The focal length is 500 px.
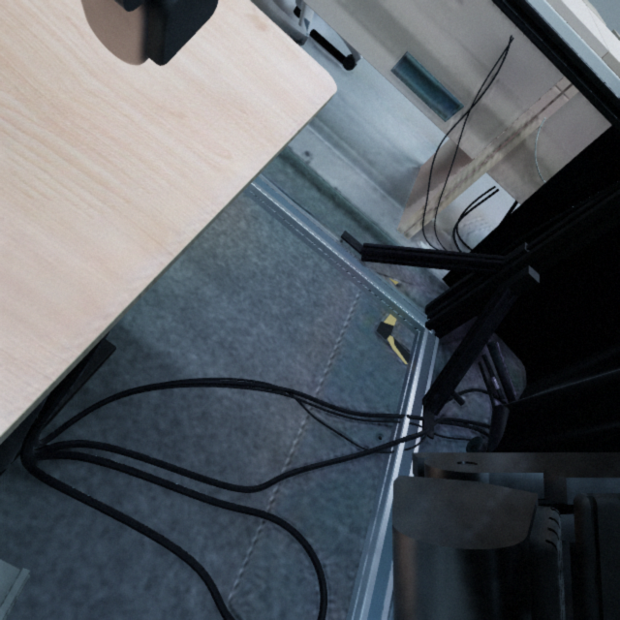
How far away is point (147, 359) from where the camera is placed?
0.917 meters

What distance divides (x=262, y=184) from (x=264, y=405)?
610mm

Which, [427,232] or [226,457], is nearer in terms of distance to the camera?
[226,457]

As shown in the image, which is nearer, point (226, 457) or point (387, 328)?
point (226, 457)

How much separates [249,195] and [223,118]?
96.1 cm

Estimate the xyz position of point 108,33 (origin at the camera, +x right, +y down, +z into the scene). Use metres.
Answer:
(-0.038, -0.052, 0.094)

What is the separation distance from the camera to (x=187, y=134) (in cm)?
34.4

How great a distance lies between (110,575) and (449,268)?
100.4cm

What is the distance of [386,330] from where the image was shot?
53.70 inches

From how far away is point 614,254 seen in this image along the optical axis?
4.176 ft

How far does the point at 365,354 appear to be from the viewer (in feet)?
4.159

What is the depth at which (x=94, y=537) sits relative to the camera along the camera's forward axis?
724 millimetres

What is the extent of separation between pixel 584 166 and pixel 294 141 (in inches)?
33.20

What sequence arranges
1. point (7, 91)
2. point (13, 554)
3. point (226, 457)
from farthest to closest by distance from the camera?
1. point (226, 457)
2. point (13, 554)
3. point (7, 91)

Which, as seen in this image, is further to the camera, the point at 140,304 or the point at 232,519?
the point at 140,304

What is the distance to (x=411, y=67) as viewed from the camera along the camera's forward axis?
136.3cm

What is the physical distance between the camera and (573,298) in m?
1.393

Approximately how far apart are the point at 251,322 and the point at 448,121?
2.724ft

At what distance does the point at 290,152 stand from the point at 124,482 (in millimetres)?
1105

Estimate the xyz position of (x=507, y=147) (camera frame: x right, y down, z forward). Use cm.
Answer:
(55.6, -45.7, 140.8)

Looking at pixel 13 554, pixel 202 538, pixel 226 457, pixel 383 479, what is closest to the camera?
pixel 13 554

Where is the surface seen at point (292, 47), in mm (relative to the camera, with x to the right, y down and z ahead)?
(-18, -270, 515)

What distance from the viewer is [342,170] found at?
169.0 cm
